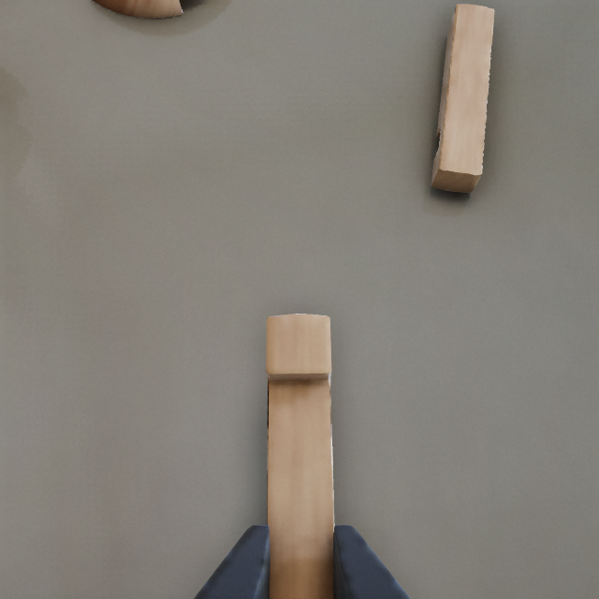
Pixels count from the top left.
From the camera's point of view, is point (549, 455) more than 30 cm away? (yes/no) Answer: No.
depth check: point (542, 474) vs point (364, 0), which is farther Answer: point (364, 0)
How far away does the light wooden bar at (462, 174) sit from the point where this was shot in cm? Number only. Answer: 15.7
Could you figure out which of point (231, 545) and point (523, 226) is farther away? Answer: point (523, 226)
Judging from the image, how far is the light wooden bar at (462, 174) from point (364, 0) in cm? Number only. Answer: 7.5
